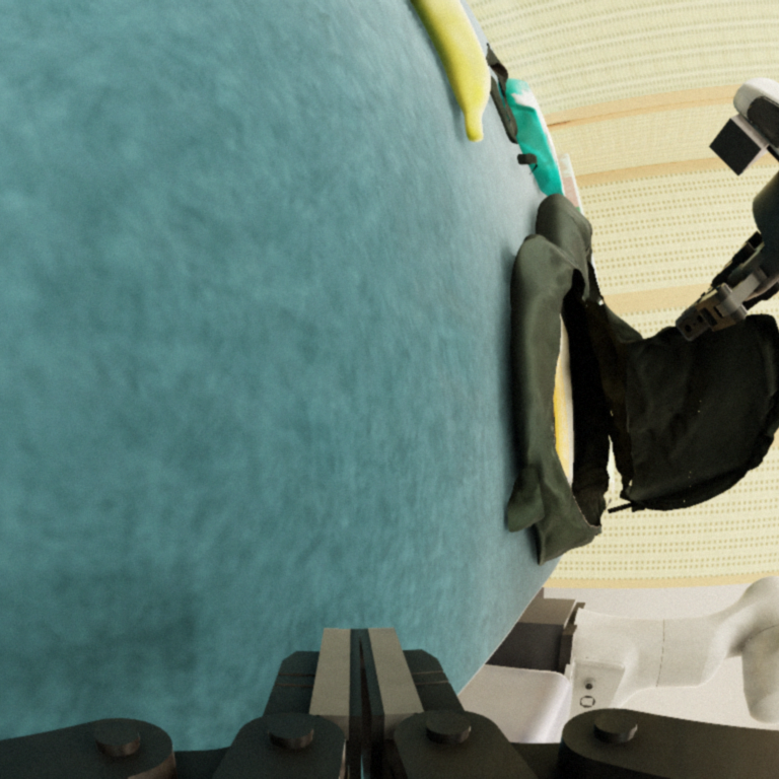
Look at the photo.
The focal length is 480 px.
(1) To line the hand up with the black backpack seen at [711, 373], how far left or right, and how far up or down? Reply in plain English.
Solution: 304 mm to the right and 103 mm up in the gripper's own frame.
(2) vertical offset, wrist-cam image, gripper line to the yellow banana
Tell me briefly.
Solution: Approximately 314 mm up.
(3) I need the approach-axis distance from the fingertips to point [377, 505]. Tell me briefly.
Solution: Estimated 84 mm.
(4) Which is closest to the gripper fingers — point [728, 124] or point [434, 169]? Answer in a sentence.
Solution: It would be point [434, 169].
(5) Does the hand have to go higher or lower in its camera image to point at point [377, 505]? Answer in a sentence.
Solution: The gripper should go up.
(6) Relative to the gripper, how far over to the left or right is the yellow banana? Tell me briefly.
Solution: 91 mm to the right, roughly.
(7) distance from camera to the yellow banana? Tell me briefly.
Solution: Close to 288 mm.
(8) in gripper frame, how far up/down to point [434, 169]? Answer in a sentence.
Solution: The TCP, moving up or down in the end effector's frame to center on point [434, 169], needs to go 203 mm up.
